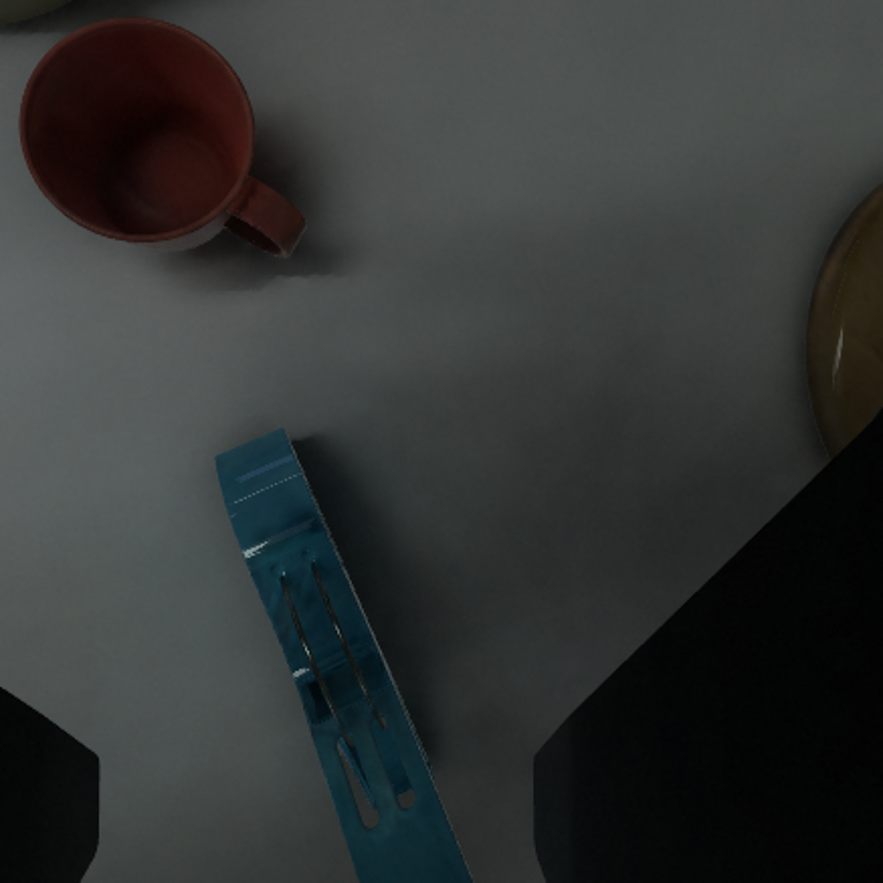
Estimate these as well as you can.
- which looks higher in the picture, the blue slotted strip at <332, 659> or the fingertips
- In the picture, the blue slotted strip at <332, 659> appears higher than the fingertips.
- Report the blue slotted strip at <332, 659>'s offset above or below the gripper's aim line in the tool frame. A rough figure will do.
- It's 0.02 m down.
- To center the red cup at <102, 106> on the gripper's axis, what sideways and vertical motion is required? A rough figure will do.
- Move the gripper 0.07 m left and 0.13 m up.
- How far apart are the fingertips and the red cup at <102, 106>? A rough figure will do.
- About 0.18 m straight-line.
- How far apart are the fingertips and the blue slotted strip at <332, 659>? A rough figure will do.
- About 0.08 m straight-line.
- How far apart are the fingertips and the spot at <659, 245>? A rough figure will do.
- About 0.21 m straight-line.
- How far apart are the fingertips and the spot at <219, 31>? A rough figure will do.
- About 0.21 m straight-line.
